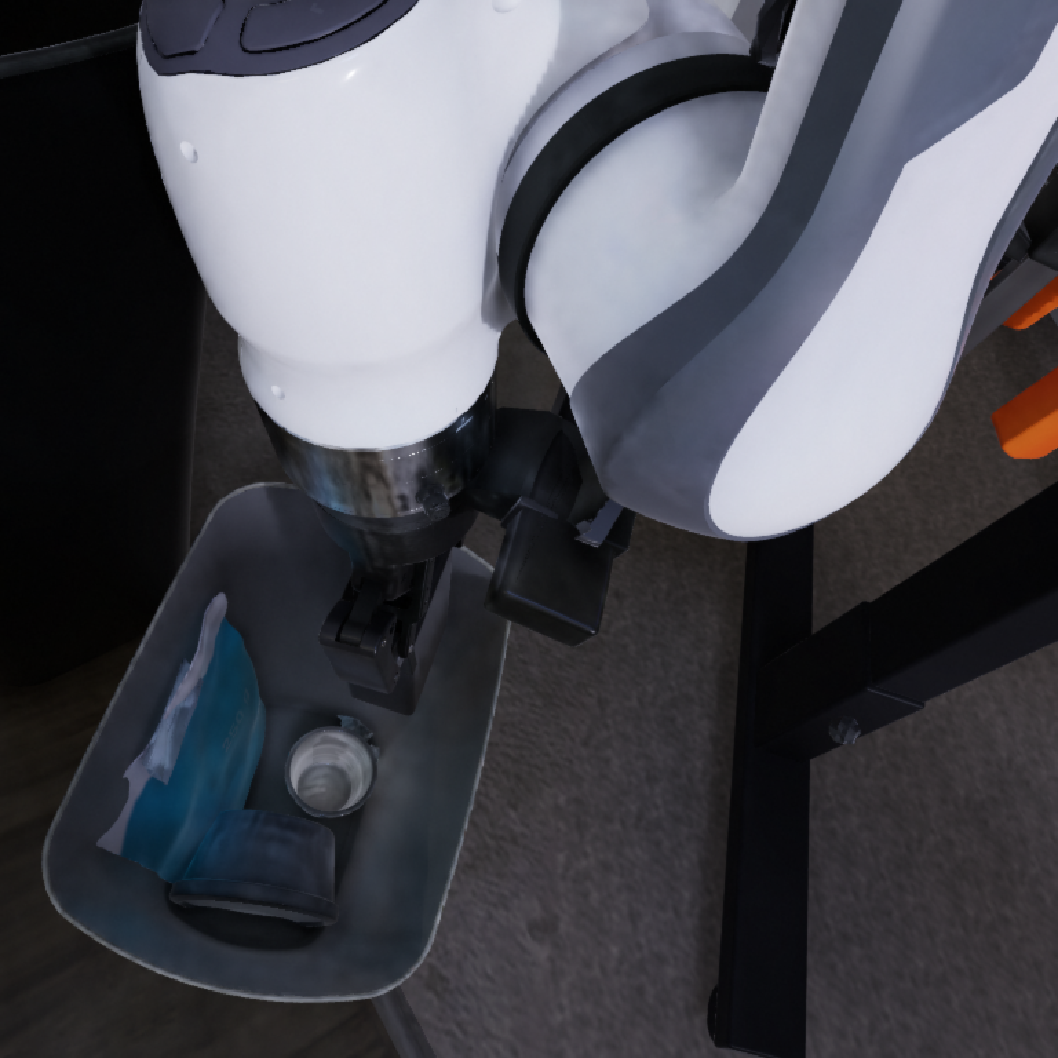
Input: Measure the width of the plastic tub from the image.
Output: 0.103 meters
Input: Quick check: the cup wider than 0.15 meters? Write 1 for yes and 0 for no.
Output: 0
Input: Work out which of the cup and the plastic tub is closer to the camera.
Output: the plastic tub
